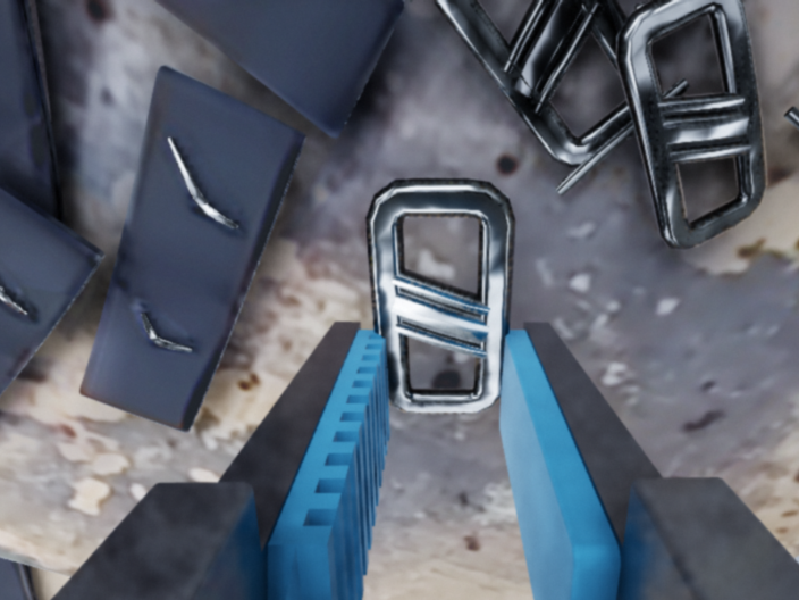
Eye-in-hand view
Width of the metal buckle located at column 479, row 317 please.
1.8 cm.
What is the depth value of the loose buckle located at column 684, row 132?
8.3 cm.
If I'm looking through this camera, how far away is the metal buckle located at column 479, row 317?
7.9 cm.
